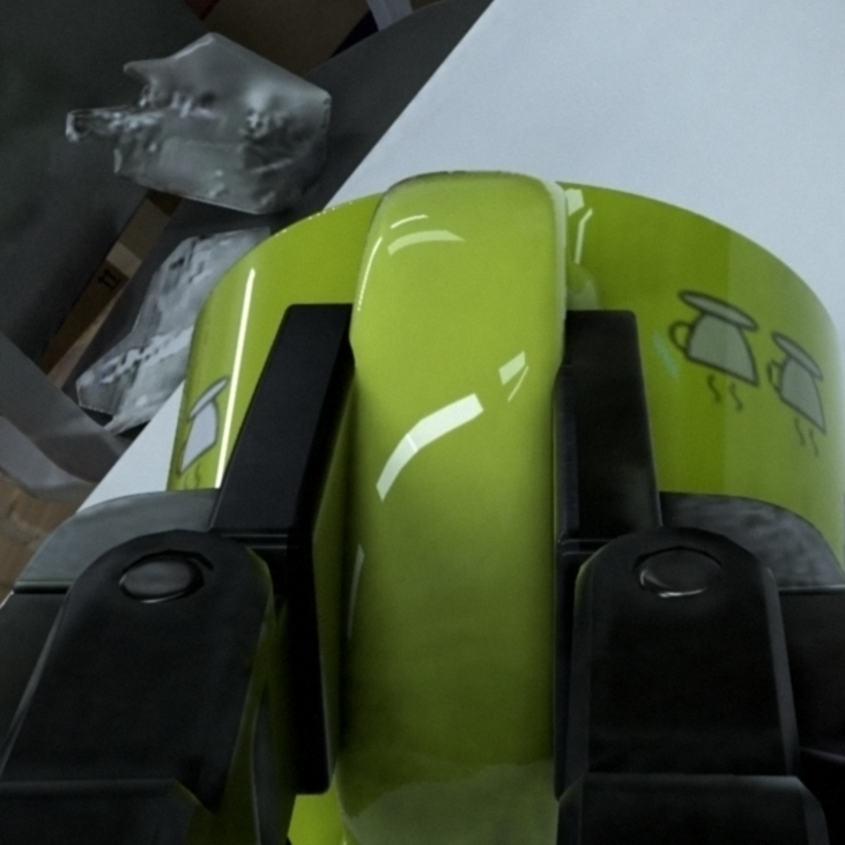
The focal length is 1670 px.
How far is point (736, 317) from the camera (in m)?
0.18
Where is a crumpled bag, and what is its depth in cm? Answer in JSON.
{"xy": [201, 101], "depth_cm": 144.4}
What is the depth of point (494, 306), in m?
0.13
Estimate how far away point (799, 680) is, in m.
0.10
